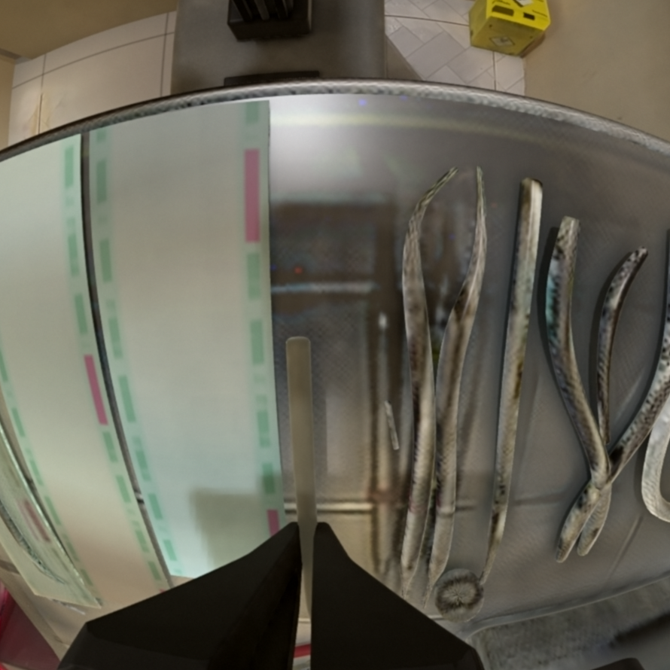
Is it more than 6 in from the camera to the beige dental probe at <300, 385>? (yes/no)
no
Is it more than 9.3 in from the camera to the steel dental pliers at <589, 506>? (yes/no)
no
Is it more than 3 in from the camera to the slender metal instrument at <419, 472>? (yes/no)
yes
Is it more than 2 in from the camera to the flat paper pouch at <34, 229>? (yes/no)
yes
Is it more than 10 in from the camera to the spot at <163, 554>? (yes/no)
no
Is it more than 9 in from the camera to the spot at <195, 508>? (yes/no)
no
